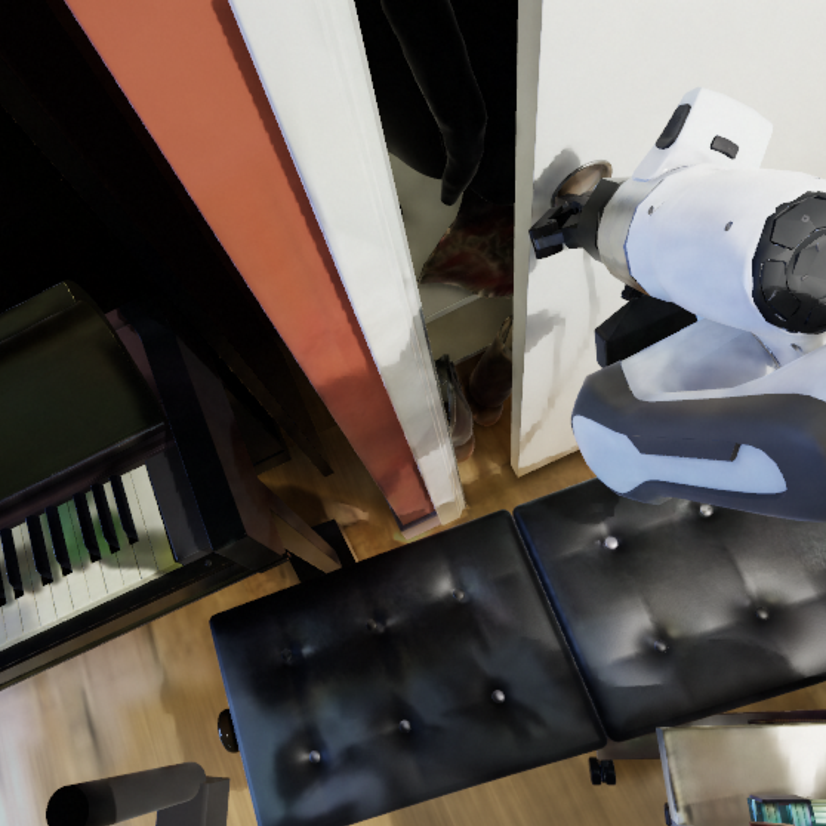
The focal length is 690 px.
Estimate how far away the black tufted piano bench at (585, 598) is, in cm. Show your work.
Real span ≈ 34.8 cm
Endpoints: (553, 491), (629, 739)
Span in pixels = √((629 − 553)² + (739 − 491)²) = 259 px
Distance from the camera = focal length × real span ÷ span in pixels = 690 × 34.8 ÷ 259 = 92.7 cm
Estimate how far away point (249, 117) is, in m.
0.439
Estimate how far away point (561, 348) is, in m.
0.979
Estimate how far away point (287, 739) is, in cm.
99.9
